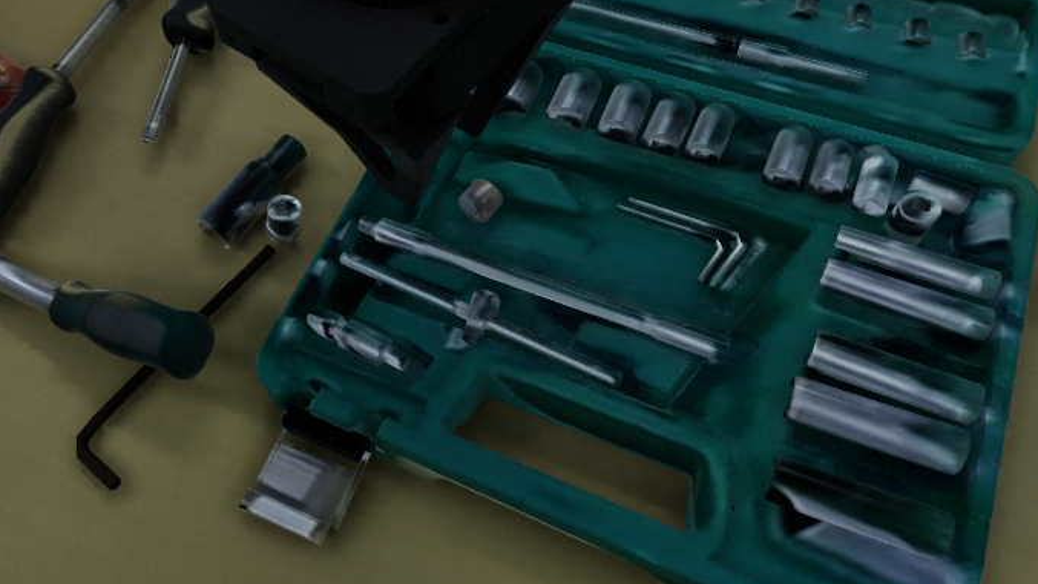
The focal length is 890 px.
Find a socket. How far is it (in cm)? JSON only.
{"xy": [623, 120], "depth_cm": 35.2}
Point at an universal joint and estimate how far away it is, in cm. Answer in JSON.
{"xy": [321, 322], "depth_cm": 32.2}
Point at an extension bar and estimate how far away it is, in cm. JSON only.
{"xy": [385, 229], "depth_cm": 33.7}
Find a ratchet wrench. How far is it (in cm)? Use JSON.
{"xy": [131, 324], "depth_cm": 31.5}
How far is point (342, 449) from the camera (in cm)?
30.3
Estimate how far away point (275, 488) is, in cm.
30.7
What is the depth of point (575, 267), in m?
0.337
